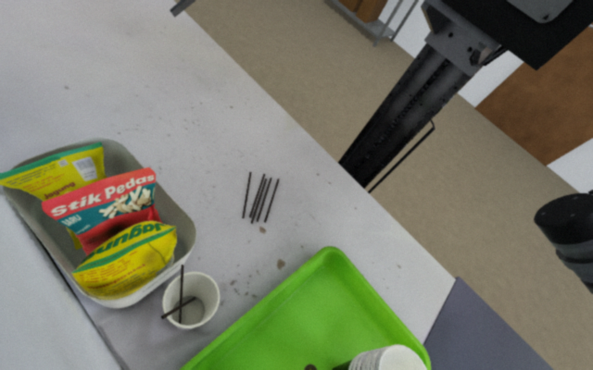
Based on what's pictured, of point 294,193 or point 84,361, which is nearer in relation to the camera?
point 84,361

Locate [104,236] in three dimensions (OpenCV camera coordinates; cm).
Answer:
(-26.6, 7.1, 39.8)

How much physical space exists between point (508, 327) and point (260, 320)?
1.933 feet

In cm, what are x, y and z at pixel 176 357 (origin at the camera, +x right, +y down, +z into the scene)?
(-17.7, 25.5, 42.5)

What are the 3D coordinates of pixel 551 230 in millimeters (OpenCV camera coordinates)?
(289, 52, 326)

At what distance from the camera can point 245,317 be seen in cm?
44.6

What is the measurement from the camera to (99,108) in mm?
616

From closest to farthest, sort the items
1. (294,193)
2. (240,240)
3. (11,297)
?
(11,297), (240,240), (294,193)

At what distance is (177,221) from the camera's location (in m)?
0.485

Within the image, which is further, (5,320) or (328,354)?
(328,354)

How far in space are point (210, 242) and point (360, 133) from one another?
631 millimetres

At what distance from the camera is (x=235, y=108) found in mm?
760

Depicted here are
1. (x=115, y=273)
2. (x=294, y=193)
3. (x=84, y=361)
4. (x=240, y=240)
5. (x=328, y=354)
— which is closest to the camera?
(x=84, y=361)

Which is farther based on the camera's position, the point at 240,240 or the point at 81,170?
the point at 240,240

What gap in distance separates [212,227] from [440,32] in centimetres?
66.2

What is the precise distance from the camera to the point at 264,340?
0.473m

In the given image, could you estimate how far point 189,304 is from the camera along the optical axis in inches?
18.19

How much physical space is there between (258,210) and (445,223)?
1.694m

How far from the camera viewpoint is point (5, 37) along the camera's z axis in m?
0.635

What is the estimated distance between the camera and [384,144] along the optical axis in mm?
961

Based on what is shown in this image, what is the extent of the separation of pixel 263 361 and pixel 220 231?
0.769 feet

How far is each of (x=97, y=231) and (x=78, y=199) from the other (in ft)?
0.159

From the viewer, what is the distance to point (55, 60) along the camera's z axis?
0.646m
